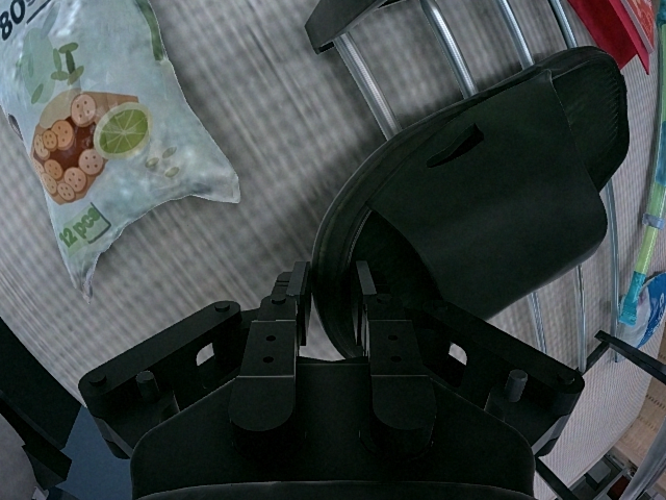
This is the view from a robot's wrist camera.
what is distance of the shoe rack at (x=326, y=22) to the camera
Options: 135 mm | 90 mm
135 mm
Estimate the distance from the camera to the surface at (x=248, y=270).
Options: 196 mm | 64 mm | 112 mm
196 mm
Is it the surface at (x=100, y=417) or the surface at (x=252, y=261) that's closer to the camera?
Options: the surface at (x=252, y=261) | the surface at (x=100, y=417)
the surface at (x=100, y=417)
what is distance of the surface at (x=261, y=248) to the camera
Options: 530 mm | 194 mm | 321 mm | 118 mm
194 mm
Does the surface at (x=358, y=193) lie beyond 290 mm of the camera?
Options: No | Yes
No
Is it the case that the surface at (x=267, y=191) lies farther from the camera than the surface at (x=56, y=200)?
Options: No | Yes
Yes
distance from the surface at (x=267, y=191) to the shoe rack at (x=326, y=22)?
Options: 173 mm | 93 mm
93 mm
